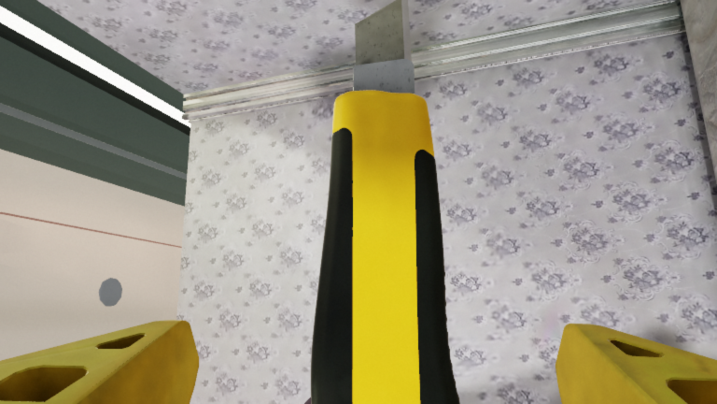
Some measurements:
The z-distance from the camera to the surface at [380, 93] is 141 mm.
The z-distance from the camera to the surface at [486, 223] is 785 mm.
The z-distance from the camera to the surface at [644, 206] is 713 mm.
